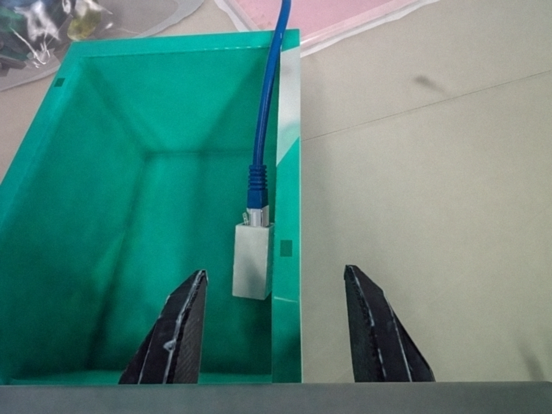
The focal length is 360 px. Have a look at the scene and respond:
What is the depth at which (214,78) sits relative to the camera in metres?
0.19

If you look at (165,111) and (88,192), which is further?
(165,111)

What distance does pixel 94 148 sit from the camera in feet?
0.63

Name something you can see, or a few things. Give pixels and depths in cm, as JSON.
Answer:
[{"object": "blue cable", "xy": [261, 215], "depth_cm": 17.2}]

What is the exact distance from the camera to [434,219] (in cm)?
20.7

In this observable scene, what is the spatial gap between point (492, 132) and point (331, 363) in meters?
0.18

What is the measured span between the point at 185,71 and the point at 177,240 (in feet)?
0.31

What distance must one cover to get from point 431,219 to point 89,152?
19.0 centimetres

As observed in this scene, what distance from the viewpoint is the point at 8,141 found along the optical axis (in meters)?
0.27

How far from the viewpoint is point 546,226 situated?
199mm

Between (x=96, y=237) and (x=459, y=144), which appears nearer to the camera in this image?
(x=96, y=237)

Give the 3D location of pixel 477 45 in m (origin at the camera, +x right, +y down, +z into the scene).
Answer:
(0.155, -0.125, 0.279)

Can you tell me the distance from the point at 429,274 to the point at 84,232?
0.18 m

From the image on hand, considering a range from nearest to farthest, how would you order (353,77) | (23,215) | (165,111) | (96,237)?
(23,215), (96,237), (165,111), (353,77)

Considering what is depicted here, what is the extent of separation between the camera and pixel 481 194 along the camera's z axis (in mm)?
213

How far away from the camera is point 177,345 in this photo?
9.0 centimetres

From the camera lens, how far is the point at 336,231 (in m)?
0.21

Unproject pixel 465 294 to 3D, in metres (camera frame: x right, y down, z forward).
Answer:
(0.097, 0.044, 0.185)
